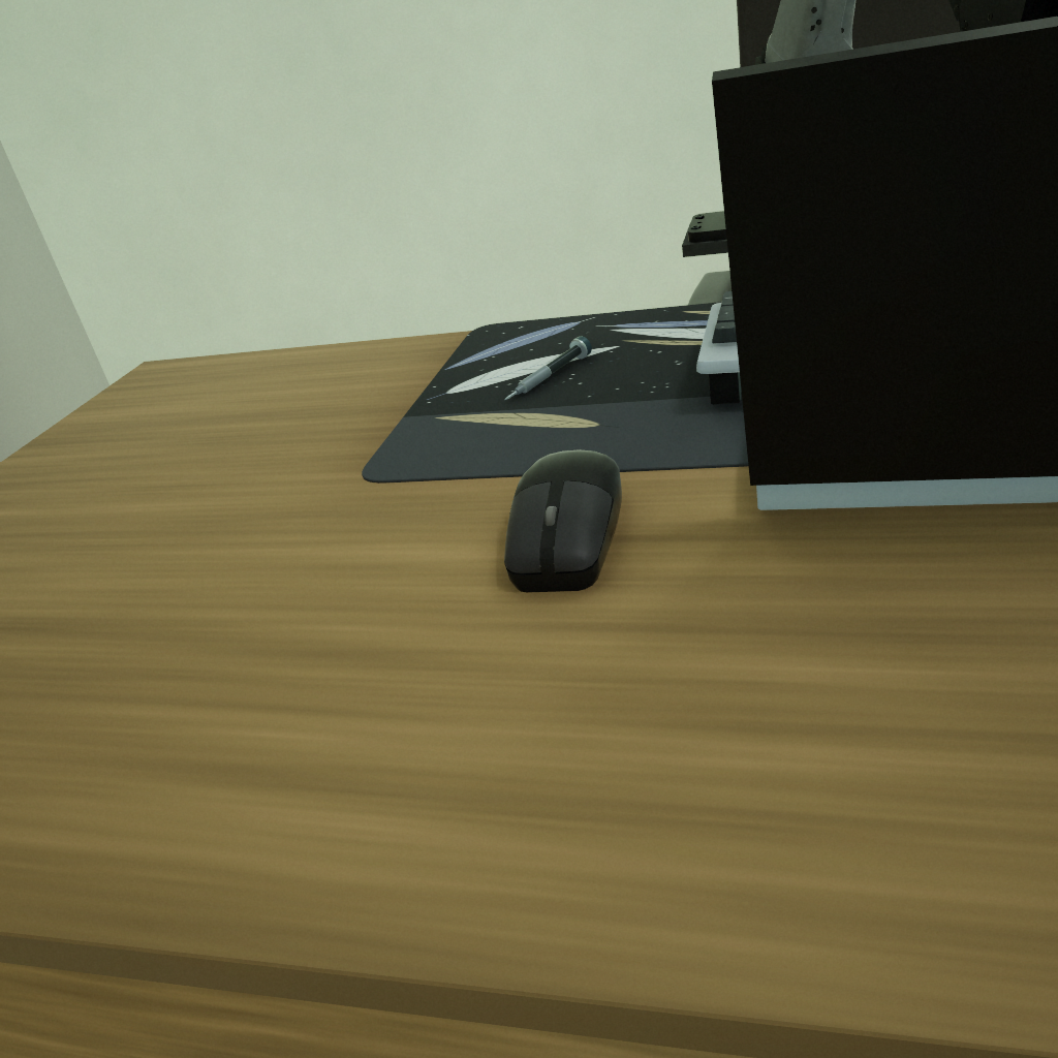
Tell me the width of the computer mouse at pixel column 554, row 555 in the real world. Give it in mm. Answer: 60 mm.
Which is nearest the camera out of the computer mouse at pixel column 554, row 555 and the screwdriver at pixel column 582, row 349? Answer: The computer mouse.
